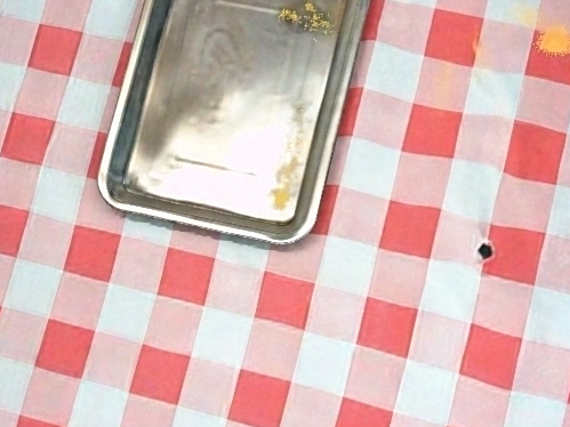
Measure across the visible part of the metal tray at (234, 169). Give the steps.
Real size ≈ 17.8 cm
Edge pixels: (125, 68), (341, 120)
Size in pixels = √((341 - 125)² + (120 - 68)²) = 222 px
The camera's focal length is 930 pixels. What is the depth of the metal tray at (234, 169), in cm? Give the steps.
Distance = focal length × real size / size in pixels = 930 × 17.8 / 222 = 74.6 cm
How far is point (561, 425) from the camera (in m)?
0.676
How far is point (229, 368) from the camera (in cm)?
71.3
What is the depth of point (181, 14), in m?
0.760
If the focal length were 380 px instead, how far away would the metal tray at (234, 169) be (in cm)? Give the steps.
Distance = focal length × real size / size in pixels = 380 × 17.8 / 222 = 30.5 cm
